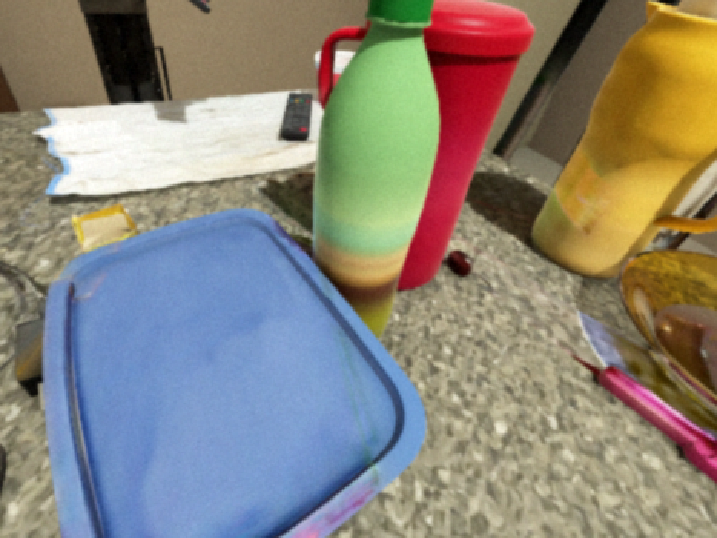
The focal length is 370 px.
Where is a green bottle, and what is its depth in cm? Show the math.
Position in the image: (378, 186)
Opposite edges: (316, 164), (429, 183)
Size in the image = sqrt((429 - 316)**2 + (183 - 164)**2) = 115 px
Real size ~ 6.5 cm
Depth = focal length * real size / size in the image = 370 * 6.5 / 115 = 20.9 cm
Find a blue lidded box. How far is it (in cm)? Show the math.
Position in the image: (234, 401)
Opposite edges: (46, 433), (408, 377)
Size in the image = sqrt((408 - 46)**2 + (433 - 377)**2) = 366 px
Real size ~ 16.8 cm
Depth = focal length * real size / size in the image = 370 * 16.8 / 366 = 17.0 cm
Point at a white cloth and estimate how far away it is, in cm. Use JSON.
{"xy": [232, 123], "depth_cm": 60.3}
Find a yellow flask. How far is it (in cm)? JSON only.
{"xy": [682, 71], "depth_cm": 26.9}
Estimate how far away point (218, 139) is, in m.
0.558
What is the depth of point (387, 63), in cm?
17.6
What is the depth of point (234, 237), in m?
0.280
